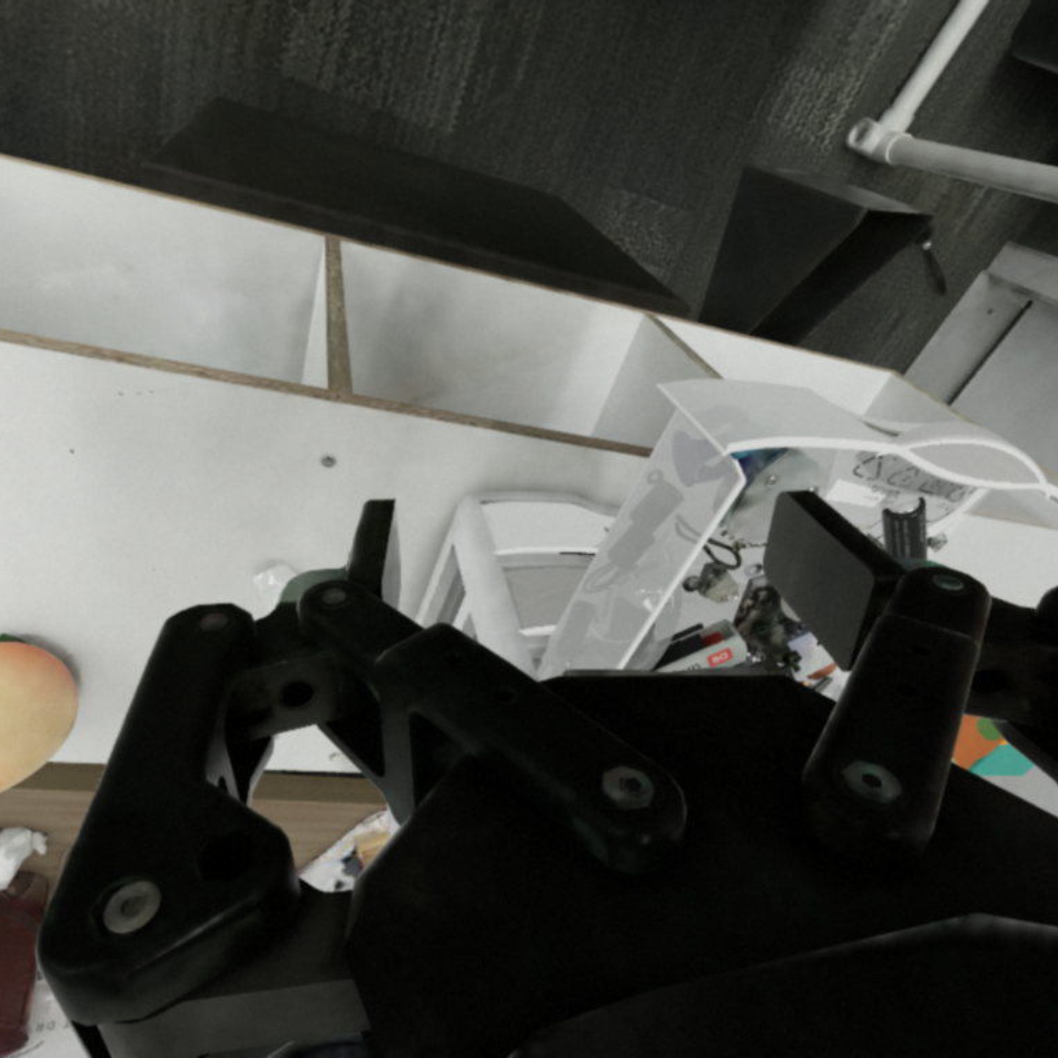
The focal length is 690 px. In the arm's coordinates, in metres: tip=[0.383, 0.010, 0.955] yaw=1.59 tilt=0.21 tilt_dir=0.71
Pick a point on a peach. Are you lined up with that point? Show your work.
Peach: at (6, 714)
Where the gripper would land: (366, 102)
Gap right in the picture ≈ -0.244 m
Gap up in the picture ≈ -0.180 m
Picture right, in the arm's axes = (cos(yaw), sin(yaw)) = (cos(1.59), sin(1.59)) = (-0.019, 1.000)
Picture up, in the arm's axes = (-sin(yaw), cos(yaw)) = (-1.000, -0.019)
Move = gap right * picture right + gap up * picture up = -0.244 * (-0.019, 1.000) + (-0.180) * (-1.000, -0.019) = (0.185, -0.241) m
Goal = tip + move = (0.383, 0.010) + (0.185, -0.241) = (0.568, -0.231) m
Distance to move = sqrt(0.185^2 + (-0.241)^2) = 0.304 m
Lined up (within 0.02 m)? 0.304 >= 0.02, so no
